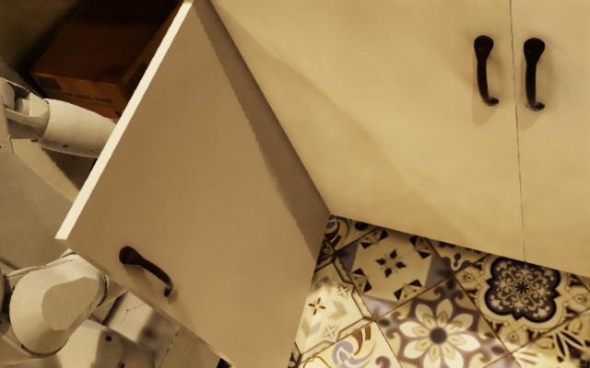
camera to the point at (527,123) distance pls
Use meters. Approximately 0.77 meters.
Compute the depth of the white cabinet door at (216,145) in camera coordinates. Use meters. 0.89 meters or so.
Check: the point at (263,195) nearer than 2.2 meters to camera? Yes.
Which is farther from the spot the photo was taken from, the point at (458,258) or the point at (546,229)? The point at (458,258), by depth.
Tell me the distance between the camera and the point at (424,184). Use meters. It's about 1.03 meters away.
